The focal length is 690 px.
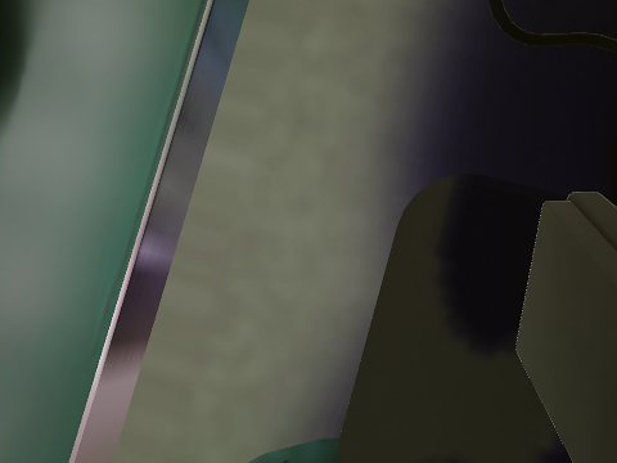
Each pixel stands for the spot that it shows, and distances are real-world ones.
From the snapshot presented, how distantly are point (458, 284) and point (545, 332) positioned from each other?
1.288 feet

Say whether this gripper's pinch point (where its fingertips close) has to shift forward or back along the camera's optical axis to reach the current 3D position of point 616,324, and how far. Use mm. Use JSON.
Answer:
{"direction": "back", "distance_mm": 22}

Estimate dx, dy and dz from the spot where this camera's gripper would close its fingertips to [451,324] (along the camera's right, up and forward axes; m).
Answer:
(0.104, -0.056, 0.378)

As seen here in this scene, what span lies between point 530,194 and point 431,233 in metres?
0.071

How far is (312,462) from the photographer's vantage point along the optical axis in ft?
2.272

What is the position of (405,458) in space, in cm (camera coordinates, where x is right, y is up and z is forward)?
(6.4, -15.0, 45.9)

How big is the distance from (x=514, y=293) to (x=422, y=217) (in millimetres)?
79

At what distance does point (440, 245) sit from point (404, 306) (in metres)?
0.048

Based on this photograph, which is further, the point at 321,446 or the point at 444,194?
the point at 321,446

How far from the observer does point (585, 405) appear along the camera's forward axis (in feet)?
0.240

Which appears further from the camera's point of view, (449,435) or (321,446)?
(321,446)

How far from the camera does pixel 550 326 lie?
82mm

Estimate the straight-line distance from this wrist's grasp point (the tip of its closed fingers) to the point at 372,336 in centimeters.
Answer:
39.7

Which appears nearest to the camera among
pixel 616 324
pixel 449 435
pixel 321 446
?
pixel 616 324

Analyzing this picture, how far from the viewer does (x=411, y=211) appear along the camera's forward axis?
1.581ft

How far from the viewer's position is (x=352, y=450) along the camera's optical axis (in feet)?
1.517

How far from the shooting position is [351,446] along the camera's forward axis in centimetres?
46.4

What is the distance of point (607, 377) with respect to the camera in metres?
0.068

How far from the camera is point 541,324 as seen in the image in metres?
0.085

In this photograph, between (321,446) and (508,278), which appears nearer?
(508,278)

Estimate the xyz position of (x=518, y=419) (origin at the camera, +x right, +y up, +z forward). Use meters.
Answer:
(0.136, -0.122, 0.456)

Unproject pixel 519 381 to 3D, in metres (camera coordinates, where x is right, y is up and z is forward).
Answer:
(0.138, -0.098, 0.458)

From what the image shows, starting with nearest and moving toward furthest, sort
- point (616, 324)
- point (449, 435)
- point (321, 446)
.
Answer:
point (616, 324) < point (449, 435) < point (321, 446)

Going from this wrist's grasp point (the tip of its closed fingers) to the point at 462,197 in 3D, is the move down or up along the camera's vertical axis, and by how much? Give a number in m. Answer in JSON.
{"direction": "up", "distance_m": 0.029}

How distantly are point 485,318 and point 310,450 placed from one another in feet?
1.210

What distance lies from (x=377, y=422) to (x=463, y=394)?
0.060 m

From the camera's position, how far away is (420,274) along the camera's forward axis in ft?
1.548
